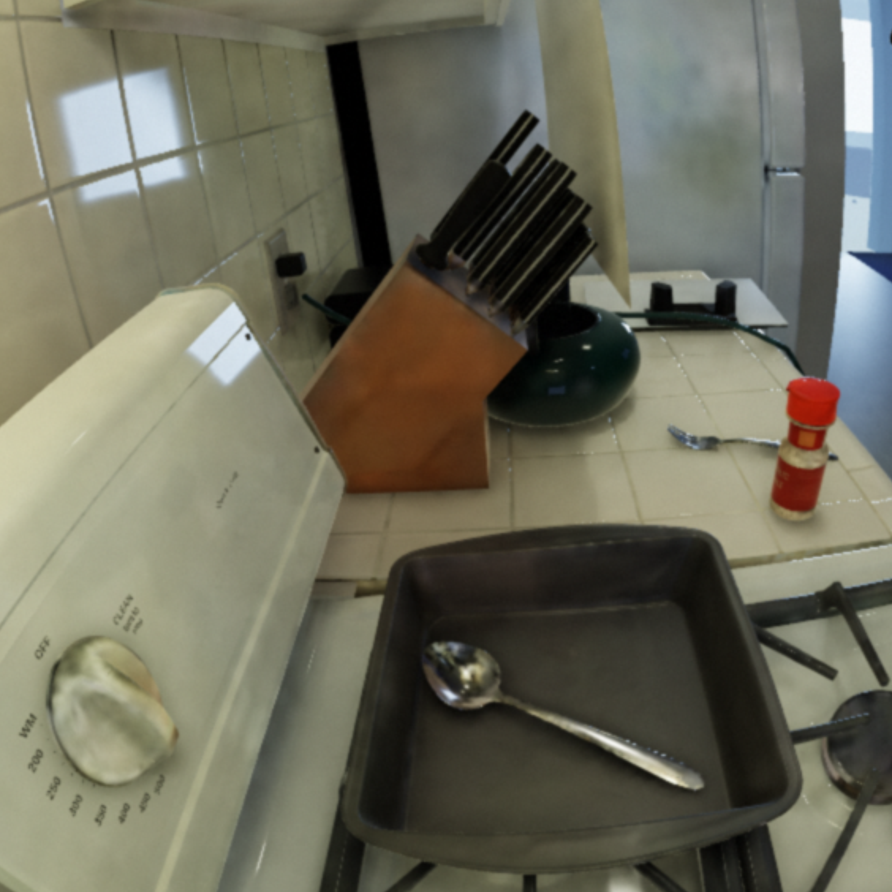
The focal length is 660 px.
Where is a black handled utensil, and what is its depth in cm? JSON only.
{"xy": [492, 171], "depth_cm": 48.7}
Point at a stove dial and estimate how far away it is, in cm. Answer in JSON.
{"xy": [111, 709], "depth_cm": 18.6}
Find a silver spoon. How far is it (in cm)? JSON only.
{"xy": [448, 663], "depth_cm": 38.5}
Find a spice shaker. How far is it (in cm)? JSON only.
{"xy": [796, 475], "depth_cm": 46.9}
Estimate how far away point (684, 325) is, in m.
0.863
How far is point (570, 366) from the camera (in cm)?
63.5
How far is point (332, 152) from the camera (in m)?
1.029
